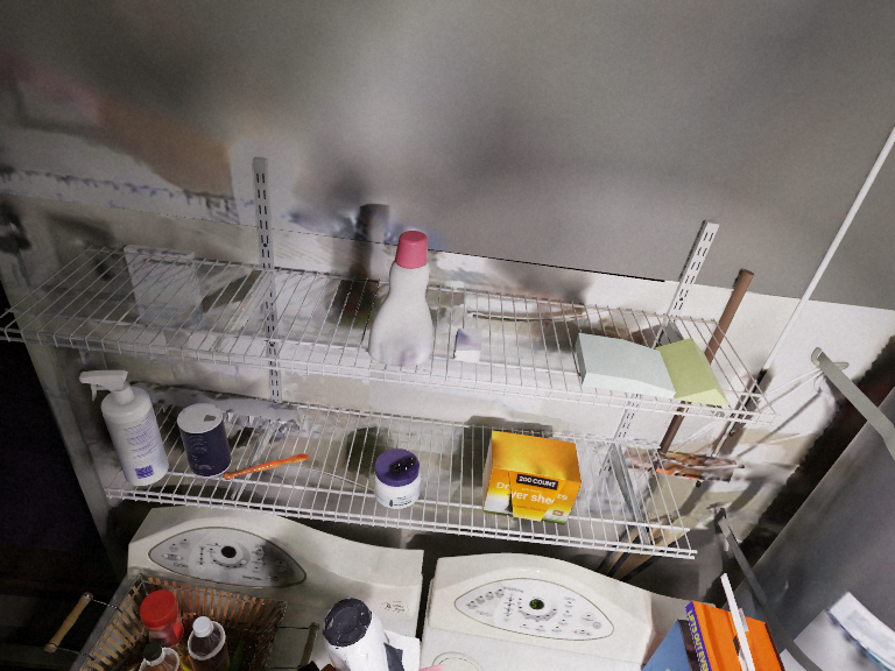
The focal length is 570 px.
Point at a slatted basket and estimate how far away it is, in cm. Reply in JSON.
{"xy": [53, 642], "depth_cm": 105.4}
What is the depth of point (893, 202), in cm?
106.0
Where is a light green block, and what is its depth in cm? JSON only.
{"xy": [677, 359], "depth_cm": 102.7}
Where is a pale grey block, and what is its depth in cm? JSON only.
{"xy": [635, 366], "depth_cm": 97.3}
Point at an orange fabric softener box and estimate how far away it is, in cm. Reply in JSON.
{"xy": [524, 470], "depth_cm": 112.0}
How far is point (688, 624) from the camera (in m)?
1.130
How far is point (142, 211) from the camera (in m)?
1.130
